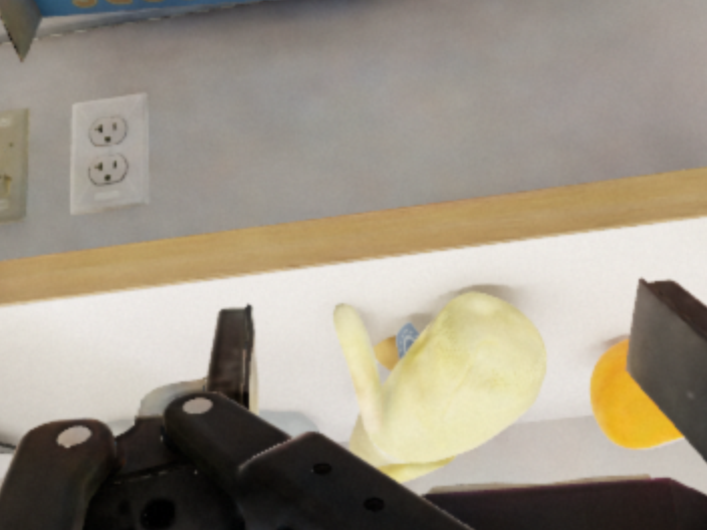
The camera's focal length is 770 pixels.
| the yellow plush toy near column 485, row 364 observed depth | 27.0cm |
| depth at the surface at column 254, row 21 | 71.7cm |
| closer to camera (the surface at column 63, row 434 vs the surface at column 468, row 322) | The surface at column 63, row 434 |
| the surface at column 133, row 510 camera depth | 11.0cm |
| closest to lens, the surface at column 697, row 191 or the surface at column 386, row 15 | The surface at column 697, row 191 |
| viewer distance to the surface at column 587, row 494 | 10.1cm |
